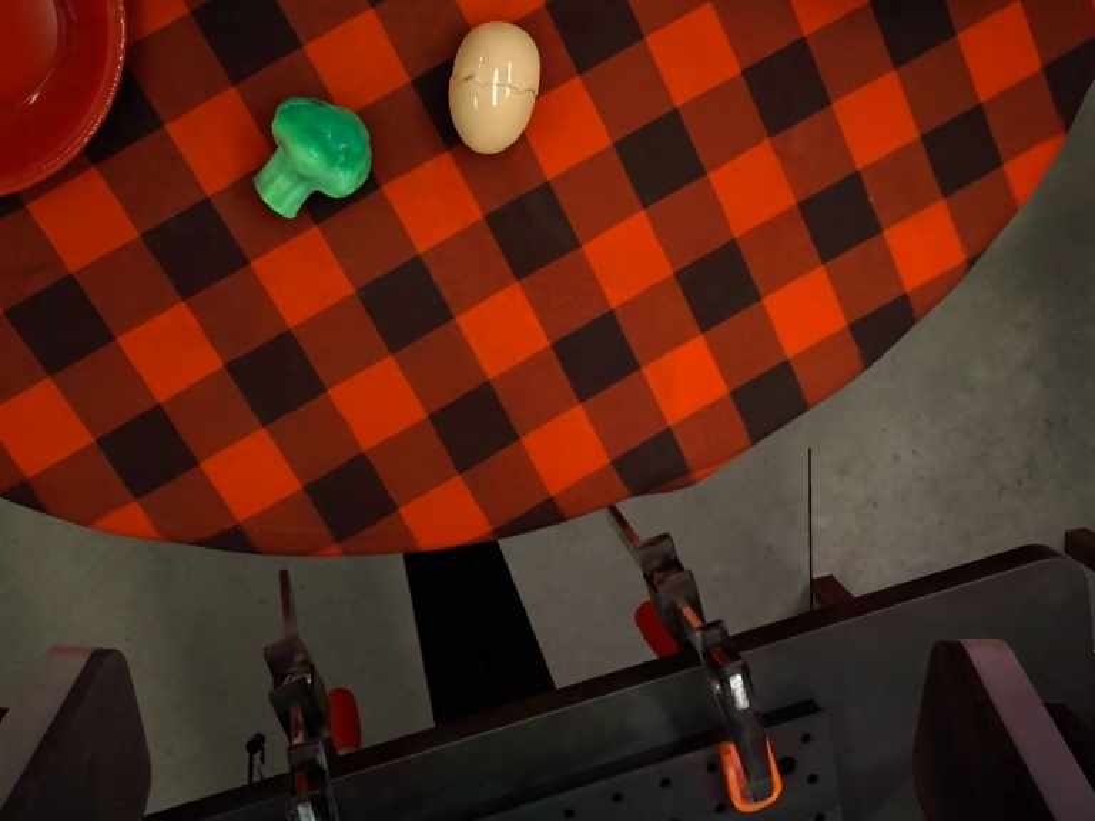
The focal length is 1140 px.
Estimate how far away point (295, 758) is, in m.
0.53
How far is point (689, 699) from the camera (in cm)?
58.0
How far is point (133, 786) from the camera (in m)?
0.12
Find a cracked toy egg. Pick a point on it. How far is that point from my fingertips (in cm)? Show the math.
Where the fingertips would meet: pixel (534, 621), depth ≈ 13.7 cm
Cracked toy egg: pixel (472, 101), depth ≈ 56.4 cm
Forward = object depth - fingertip depth = 56.4 - 13.7 = 42.7 cm
Right of the fingertips ≈ -3.6 cm
Down from the fingertips ≈ -17.8 cm
Total distance = √(forward² + right² + down²) = √(42.7² + (-3.6)² + (-17.8)²) = 46.4 cm
